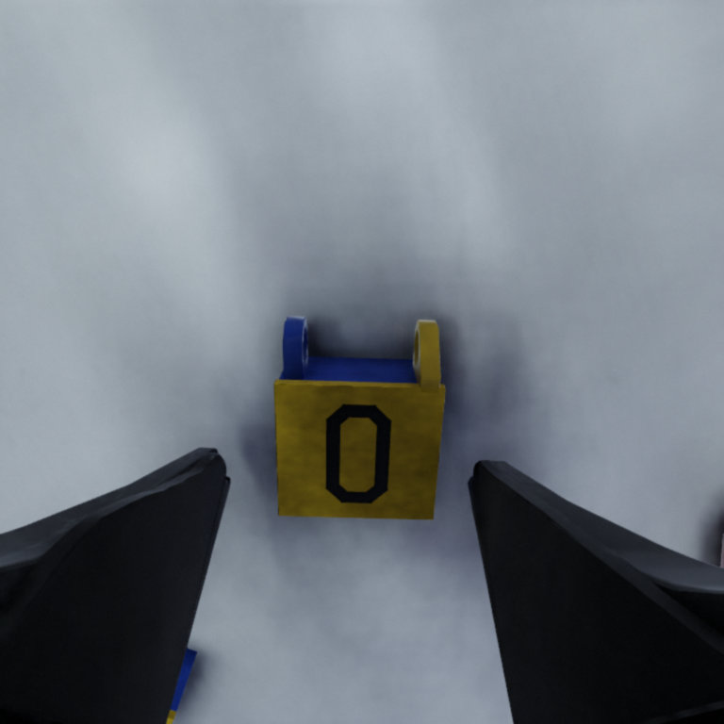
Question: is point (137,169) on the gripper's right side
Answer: No

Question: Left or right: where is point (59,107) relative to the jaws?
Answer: Left

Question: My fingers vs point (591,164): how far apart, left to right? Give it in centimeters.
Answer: Right: 6.2 cm

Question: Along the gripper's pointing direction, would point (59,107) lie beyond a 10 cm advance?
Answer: No

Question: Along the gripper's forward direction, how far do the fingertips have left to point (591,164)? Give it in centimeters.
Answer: Around 4.9 cm

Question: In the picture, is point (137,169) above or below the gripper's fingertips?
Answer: Above

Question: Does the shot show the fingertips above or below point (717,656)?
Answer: Above

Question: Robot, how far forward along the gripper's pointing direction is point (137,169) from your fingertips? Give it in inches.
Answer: Around 1.8 in

